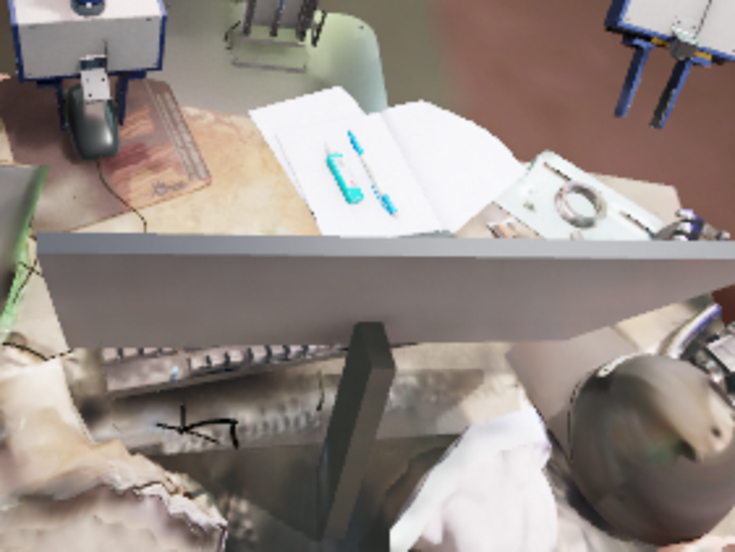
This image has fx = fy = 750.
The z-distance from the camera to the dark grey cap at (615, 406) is 0.787 m.
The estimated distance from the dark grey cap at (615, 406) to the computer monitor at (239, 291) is 0.451 m.
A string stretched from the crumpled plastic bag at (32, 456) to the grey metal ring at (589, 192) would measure 0.757 m.
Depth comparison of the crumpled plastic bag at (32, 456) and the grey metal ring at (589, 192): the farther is the grey metal ring.
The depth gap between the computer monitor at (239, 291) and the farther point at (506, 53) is 1.857 m.
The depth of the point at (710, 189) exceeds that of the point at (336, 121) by 1.302 m.
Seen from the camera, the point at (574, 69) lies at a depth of 2.400 m.
